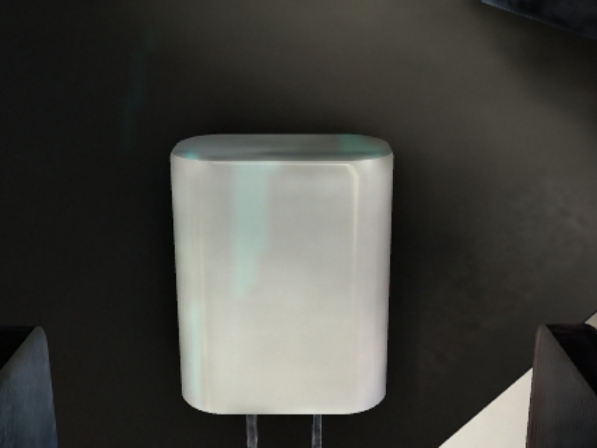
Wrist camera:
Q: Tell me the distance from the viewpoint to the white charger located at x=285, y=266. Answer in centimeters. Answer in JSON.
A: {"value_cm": 13.7}
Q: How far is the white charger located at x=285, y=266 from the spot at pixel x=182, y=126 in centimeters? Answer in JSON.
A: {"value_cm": 3.7}
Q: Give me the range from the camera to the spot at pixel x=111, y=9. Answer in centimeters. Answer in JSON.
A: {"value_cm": 14.8}
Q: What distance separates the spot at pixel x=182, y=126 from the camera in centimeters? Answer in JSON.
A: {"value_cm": 15.4}
